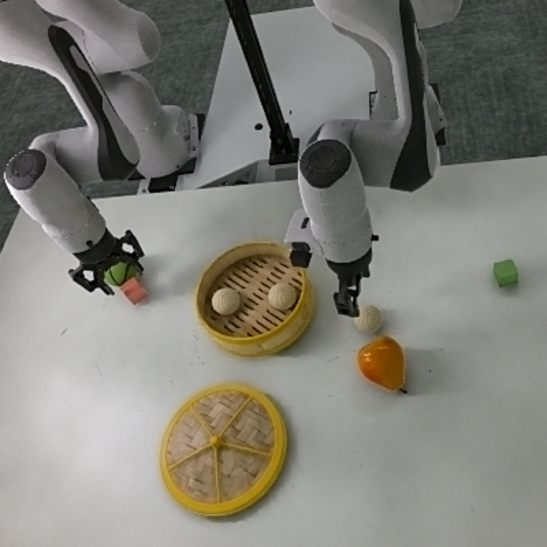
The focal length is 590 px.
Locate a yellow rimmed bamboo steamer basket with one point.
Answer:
(296, 324)

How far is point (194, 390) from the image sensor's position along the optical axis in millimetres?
1109

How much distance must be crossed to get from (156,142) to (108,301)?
1.258 ft

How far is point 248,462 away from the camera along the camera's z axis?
38.61 inches

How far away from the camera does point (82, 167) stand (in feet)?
3.31

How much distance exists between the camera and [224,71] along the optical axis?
164.2cm

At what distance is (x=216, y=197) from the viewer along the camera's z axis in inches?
53.65

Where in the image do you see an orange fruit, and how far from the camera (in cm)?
(376,368), 96.4 cm

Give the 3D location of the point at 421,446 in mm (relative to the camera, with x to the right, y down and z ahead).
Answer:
(240, 279, 942)

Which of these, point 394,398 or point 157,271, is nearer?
point 394,398

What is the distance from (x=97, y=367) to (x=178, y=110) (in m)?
0.66

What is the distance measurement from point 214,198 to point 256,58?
1.105 ft

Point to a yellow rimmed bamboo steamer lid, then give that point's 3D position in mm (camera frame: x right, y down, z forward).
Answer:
(248, 436), at (-40, 271, 1002)

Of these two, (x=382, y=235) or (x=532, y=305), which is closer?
(x=532, y=305)

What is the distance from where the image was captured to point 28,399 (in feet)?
3.92

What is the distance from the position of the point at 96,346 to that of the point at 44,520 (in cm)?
31.9

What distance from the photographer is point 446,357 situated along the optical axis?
1.01 m

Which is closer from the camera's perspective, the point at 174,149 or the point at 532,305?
the point at 532,305

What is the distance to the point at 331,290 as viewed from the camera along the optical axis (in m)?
1.15

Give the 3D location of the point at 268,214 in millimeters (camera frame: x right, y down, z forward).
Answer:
(-9, -131, 1295)
